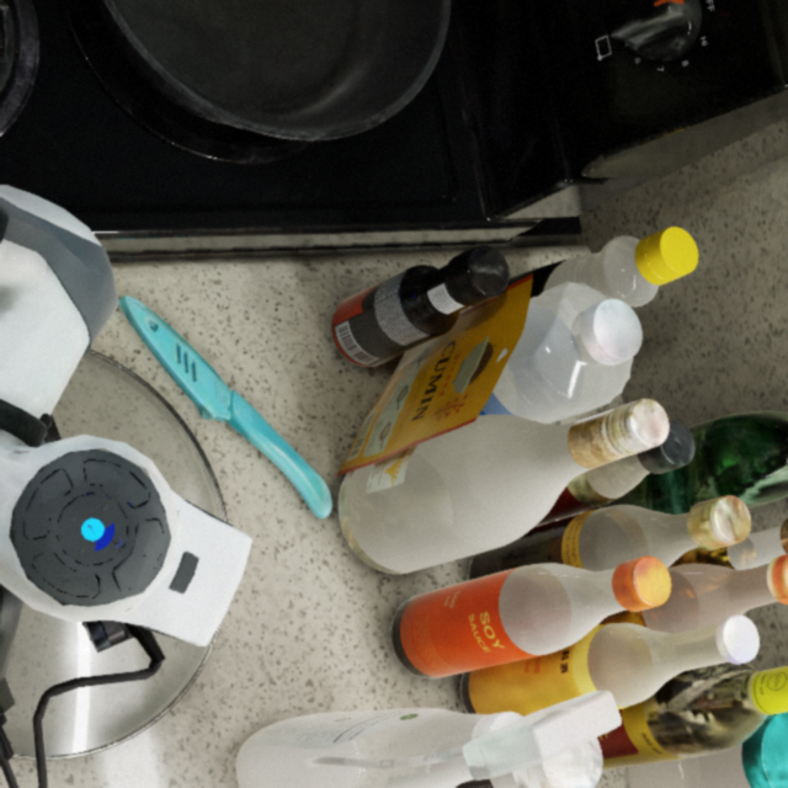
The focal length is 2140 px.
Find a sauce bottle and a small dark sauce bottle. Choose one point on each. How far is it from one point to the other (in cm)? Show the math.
Sauce bottle: pixel (550, 590), depth ≈ 132.6 cm
Small dark sauce bottle: pixel (367, 329), depth ≈ 145.4 cm
Offset across the image ≈ 20.2 cm
Depth offset = 145.4 - 132.6 = 12.8 cm
Straight-line distance = sqrt(offset across the image^2 + depth offset^2) = sqrt(20.2^2 + 12.8^2) = 23.9 cm
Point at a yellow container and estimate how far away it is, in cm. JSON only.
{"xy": [464, 356], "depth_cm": 141.7}
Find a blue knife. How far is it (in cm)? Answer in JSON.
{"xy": [190, 365], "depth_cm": 141.5}
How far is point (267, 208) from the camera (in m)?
1.42
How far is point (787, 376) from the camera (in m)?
1.48
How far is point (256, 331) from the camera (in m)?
1.46
